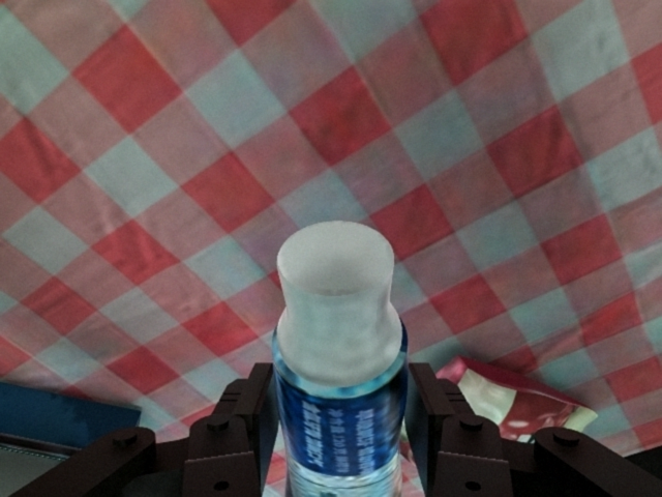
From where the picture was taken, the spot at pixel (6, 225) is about 0.23 metres away.
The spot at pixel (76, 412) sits 0.29 metres from the camera.
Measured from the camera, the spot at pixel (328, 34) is 0.18 metres away.
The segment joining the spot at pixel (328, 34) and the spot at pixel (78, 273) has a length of 0.17 metres.
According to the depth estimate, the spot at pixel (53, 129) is 0.21 metres from the camera.
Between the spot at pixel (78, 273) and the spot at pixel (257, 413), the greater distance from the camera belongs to the spot at pixel (78, 273).
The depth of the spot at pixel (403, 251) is 0.24 metres.
